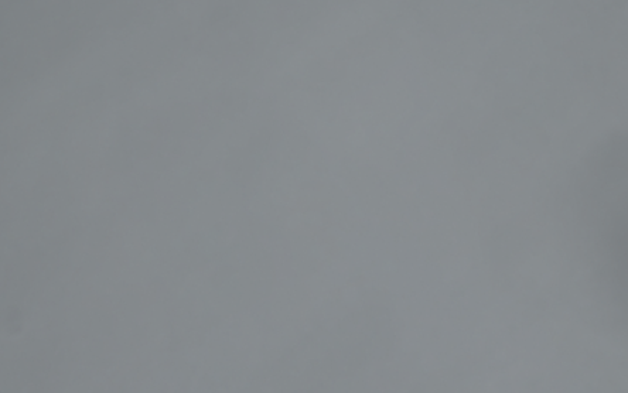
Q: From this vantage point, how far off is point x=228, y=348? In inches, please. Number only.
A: 6.1
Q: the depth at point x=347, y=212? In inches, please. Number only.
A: 6.3
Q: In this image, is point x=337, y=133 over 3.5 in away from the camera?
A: yes
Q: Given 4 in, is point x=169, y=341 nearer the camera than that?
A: no
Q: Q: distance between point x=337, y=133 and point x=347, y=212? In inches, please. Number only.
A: 0.5
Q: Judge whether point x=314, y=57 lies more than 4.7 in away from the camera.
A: yes
